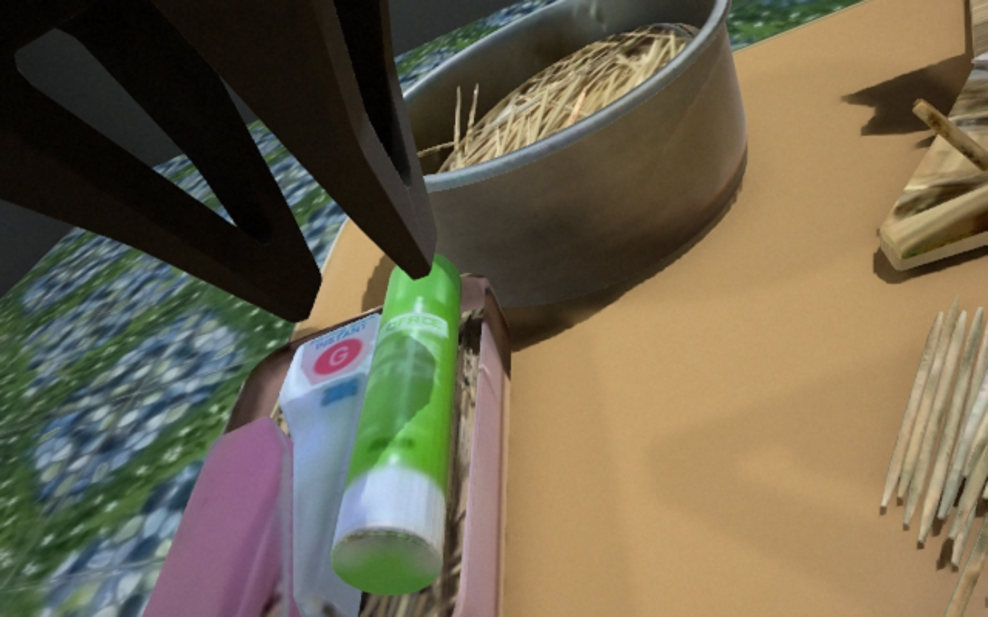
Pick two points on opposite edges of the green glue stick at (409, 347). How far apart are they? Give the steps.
Physical size ≈ 1.8 cm
Edge pixels: (375, 344), (456, 353)
Size in pixels = √((456 − 375)² + (353 − 344)²) = 81 px
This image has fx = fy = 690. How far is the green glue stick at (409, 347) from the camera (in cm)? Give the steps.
Depth = focal length × physical size ÷ size in pixels = 690 × 1.8 ÷ 81 = 15.3 cm
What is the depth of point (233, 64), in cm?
8.0
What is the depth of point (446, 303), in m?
0.163
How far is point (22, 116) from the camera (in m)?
0.086
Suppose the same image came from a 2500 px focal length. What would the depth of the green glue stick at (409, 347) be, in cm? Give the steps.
Depth = focal length × physical size ÷ size in pixels = 2500 × 1.8 ÷ 81 = 55.6 cm
